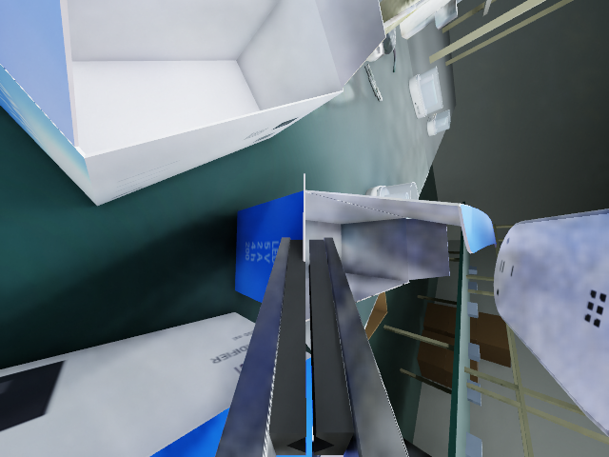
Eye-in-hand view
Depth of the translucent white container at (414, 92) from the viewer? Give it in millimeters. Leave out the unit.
798
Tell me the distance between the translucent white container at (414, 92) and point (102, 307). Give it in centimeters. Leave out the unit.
110.6
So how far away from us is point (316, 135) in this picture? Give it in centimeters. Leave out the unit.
31.7
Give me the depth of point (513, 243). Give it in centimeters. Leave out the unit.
15.1
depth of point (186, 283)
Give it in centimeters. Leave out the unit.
16.8
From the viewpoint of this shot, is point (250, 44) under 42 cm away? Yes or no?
Yes
